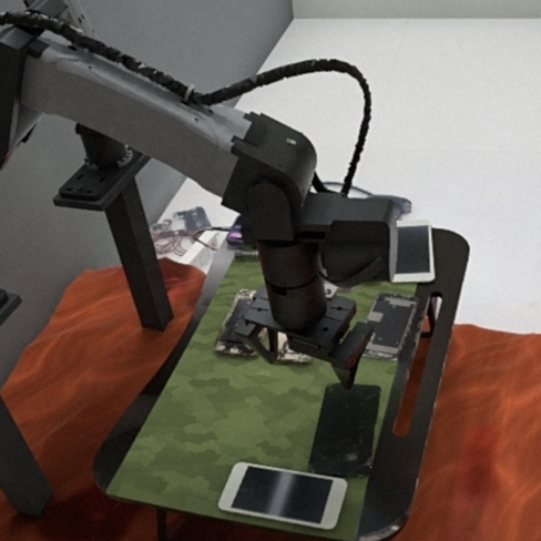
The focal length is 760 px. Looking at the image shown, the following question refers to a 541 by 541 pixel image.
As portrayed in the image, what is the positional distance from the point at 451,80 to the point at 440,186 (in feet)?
1.94

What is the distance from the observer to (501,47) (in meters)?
2.51

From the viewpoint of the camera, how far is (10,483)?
1.07 meters

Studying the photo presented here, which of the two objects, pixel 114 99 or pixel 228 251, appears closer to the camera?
pixel 114 99

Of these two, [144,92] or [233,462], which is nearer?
[144,92]

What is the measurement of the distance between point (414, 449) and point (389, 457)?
0.103 feet

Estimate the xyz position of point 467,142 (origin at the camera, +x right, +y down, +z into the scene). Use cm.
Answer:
(52.2, -33.3, 207.0)

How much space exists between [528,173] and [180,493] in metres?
1.38

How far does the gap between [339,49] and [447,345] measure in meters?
1.82

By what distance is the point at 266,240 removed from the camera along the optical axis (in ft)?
2.28

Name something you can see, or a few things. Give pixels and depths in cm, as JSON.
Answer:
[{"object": "green printed desk mat", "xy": [200, 401], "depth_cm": 98.9}, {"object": "black panel", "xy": [351, 414], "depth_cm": 93.4}, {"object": "white-framed phone screen", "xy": [243, 486], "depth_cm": 86.4}]

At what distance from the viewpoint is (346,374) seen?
0.75m

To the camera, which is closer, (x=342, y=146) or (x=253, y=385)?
(x=253, y=385)

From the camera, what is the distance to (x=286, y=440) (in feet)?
3.01

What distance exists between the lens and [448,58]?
2.49 metres

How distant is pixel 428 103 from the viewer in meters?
2.27

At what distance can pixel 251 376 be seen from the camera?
1.02 metres

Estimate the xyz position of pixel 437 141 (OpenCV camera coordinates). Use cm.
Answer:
(44.7, -33.9, 209.4)
